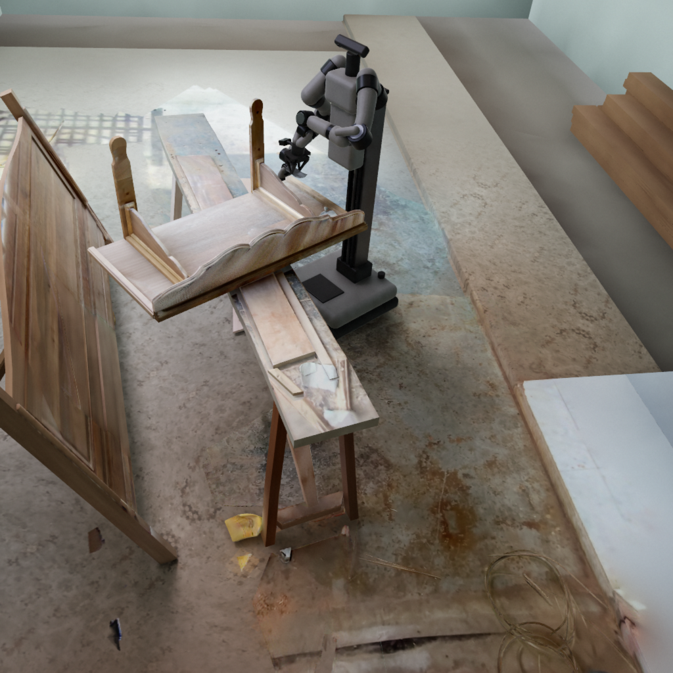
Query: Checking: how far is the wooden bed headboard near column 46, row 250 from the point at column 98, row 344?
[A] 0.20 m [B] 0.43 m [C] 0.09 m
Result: [B] 0.43 m
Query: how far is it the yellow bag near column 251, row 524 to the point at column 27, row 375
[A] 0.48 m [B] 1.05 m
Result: [B] 1.05 m
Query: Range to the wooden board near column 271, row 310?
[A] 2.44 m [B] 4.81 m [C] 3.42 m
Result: [A] 2.44 m
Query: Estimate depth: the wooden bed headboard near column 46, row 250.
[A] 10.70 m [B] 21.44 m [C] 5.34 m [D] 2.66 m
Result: [D] 2.66 m
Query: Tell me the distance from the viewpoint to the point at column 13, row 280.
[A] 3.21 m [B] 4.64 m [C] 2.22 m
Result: [C] 2.22 m
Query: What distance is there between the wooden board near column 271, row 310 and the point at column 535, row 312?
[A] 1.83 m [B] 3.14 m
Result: [A] 1.83 m
